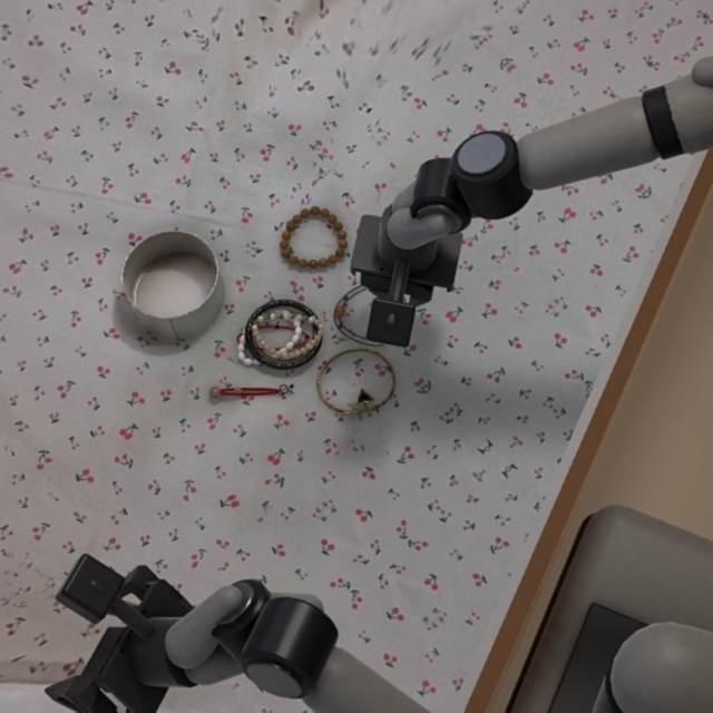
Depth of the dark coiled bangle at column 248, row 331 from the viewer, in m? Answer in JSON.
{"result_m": 2.00}
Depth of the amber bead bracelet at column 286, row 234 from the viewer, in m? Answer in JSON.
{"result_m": 2.05}
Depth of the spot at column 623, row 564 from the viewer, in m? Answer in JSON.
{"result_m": 2.28}
